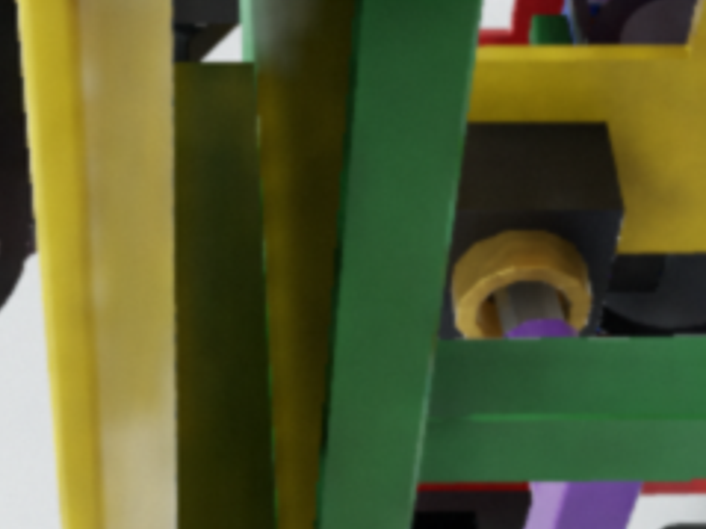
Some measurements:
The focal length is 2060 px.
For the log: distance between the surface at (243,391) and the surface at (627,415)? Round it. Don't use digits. Three centimetres
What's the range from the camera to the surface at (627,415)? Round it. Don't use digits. Fifteen centimetres
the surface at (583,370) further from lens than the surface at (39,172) Yes
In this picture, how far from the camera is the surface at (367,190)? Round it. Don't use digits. Nine centimetres
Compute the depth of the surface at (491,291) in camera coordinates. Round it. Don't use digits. Thirty-two centimetres
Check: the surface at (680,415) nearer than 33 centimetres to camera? Yes
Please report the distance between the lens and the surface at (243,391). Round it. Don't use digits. Fifteen centimetres
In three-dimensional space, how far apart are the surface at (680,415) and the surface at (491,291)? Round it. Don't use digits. Seventeen centimetres
